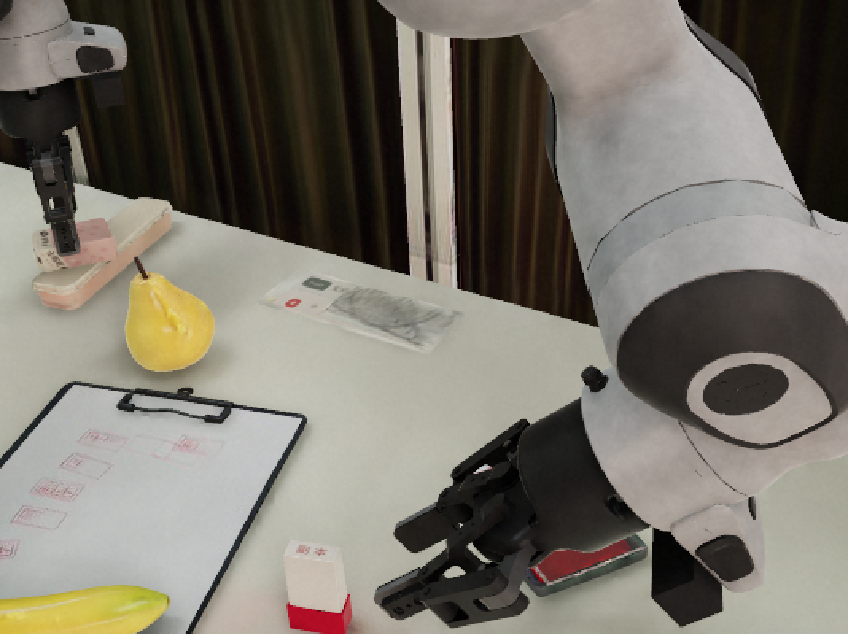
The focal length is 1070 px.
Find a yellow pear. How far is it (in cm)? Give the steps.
Location: (185, 328)
Endpoints: (128, 303), (203, 355)
Apparent size = √((203 - 128)² + (355 - 303)²) = 91 px
True size ≈ 7.7 cm
Distance from the camera = focal length × true size / apparent size = 1070 × 7.7 / 91 = 90.5 cm
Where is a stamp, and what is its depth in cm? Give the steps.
Location: (314, 603)
Endpoints: (288, 589), (345, 586)
Apparent size = √((345 - 288)² + (589 - 586)²) = 57 px
True size ≈ 3.6 cm
Distance from the camera = focal length × true size / apparent size = 1070 × 3.6 / 57 = 67.6 cm
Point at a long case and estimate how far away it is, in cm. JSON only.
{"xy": [137, 250], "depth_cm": 111.1}
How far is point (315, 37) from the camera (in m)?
1.13
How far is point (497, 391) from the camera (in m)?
0.88
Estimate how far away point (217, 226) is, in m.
1.17
